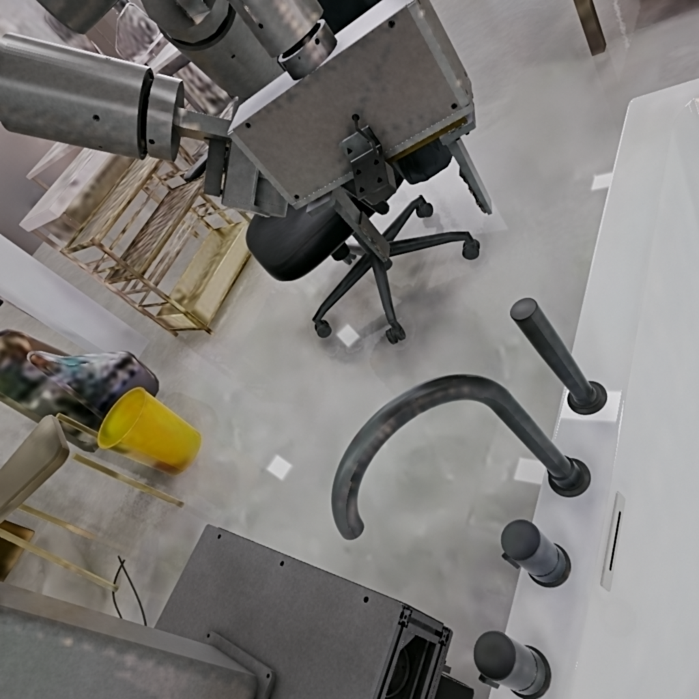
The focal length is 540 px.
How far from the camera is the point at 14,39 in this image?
0.535 m

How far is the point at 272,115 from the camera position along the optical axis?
393 mm

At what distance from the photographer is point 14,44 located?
0.530 metres

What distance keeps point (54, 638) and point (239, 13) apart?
2.203 ft

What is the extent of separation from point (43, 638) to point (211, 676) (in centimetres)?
26.1

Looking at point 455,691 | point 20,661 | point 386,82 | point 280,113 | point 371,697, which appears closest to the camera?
point 386,82

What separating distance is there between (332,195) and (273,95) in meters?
0.093

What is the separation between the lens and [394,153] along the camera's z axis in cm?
40.7

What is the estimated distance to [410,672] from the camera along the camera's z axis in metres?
0.884

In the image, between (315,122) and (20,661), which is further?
(20,661)

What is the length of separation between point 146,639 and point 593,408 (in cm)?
67.3

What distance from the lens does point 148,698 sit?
2.299 ft

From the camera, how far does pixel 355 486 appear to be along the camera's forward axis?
441 mm

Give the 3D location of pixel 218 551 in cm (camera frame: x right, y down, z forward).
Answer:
(-26.4, 40.6, 107.4)

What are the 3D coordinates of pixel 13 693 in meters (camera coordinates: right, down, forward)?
(-0.369, 0.378, 0.588)

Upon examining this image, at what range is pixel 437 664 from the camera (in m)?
0.857

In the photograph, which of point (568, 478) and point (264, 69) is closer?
point (264, 69)
